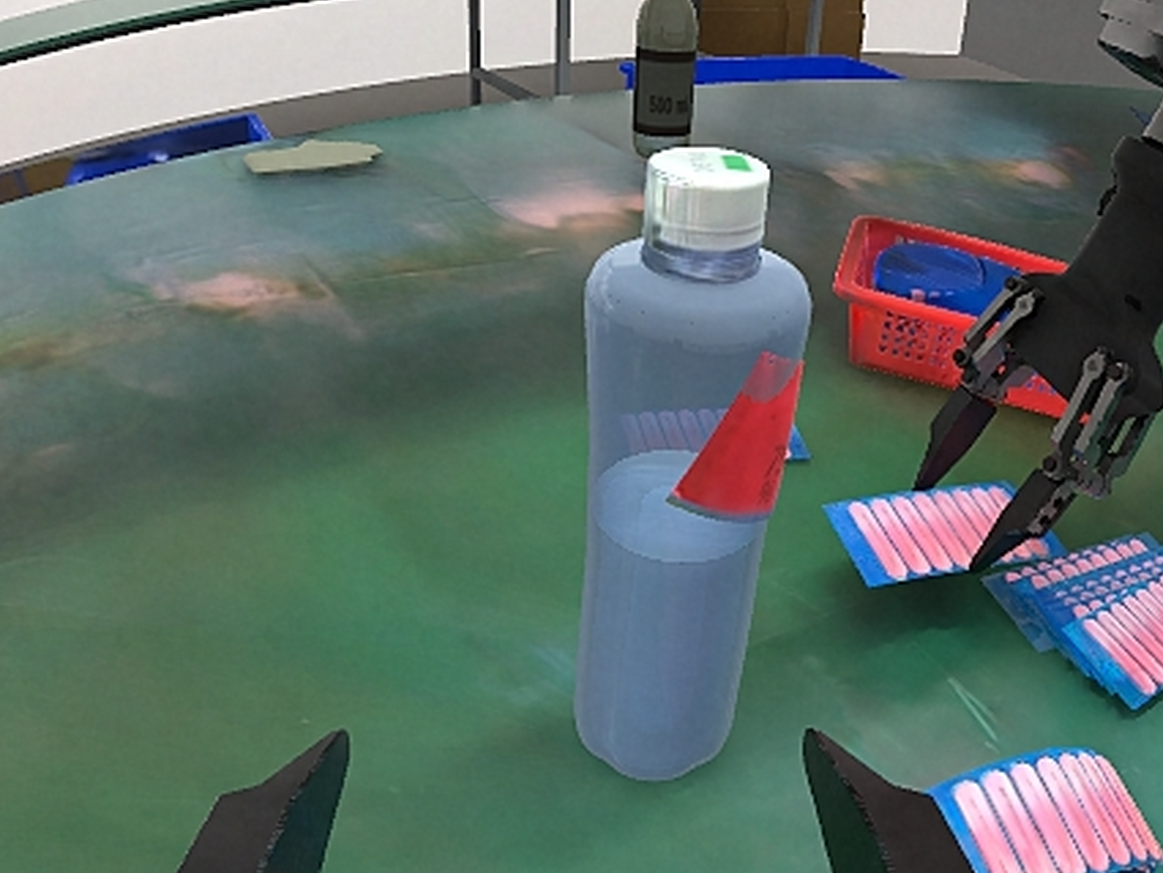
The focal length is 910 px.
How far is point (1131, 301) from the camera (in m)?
0.32
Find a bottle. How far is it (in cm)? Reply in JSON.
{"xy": [659, 15], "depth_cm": 82.8}
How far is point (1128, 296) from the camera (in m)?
0.32
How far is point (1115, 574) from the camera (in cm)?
42.6
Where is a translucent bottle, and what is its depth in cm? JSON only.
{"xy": [686, 478], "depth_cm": 24.6}
